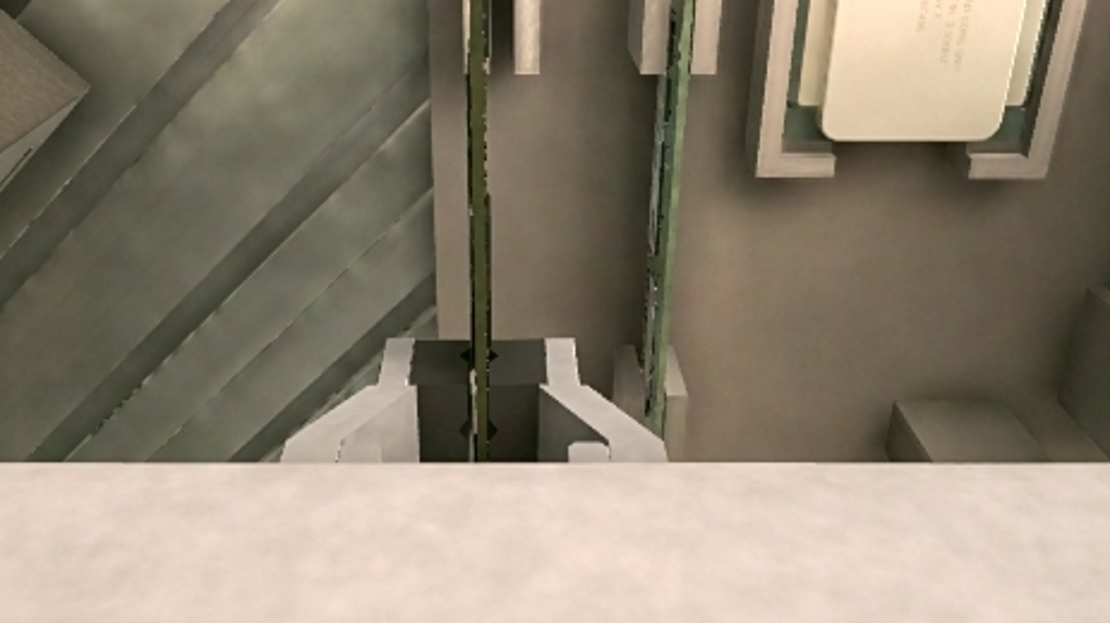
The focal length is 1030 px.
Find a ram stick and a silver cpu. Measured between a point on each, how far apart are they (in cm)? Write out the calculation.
Ram stick: pixel (480, 39), depth ≈ 13.5 cm
Silver cpu: pixel (981, 13), depth ≈ 21.4 cm
Offset in the image plane ≈ 10.4 cm
Depth offset = 21.4 − 13.5 = 7.9 cm
Total distance = √(offset in the image plane² + depth offset²) = √(10.4² + 7.9²) = 13.1 cm
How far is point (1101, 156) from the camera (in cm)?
24.3
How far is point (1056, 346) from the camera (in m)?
0.27
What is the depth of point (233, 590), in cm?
11.1
